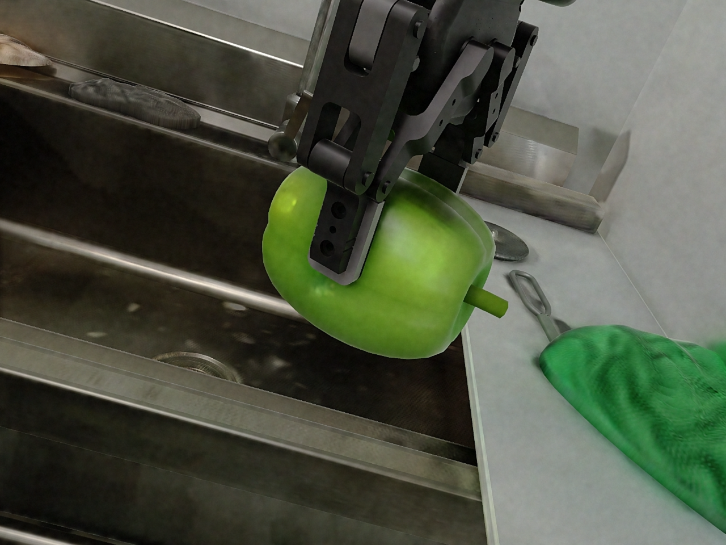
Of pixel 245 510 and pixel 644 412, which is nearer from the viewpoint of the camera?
pixel 644 412

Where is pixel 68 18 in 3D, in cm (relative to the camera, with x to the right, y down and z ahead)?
(-39.7, -34.2, 81.7)

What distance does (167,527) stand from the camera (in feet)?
1.624

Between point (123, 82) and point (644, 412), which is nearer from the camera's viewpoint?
point (644, 412)

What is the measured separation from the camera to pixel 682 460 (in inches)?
16.22

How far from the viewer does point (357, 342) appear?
259 millimetres

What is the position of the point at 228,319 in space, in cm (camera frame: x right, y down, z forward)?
(-18.5, 6.4, 83.4)

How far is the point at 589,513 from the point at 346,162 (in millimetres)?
289

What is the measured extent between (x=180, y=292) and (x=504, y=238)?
45.5cm

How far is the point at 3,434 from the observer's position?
458 millimetres

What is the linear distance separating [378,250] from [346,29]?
8.5cm

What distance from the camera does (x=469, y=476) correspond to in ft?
1.249

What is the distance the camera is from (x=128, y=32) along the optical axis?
82.1 centimetres

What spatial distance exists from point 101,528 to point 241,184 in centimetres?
45.4

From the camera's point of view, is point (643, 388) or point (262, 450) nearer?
point (262, 450)

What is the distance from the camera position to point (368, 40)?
0.178 m

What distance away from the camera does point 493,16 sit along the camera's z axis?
0.744 feet
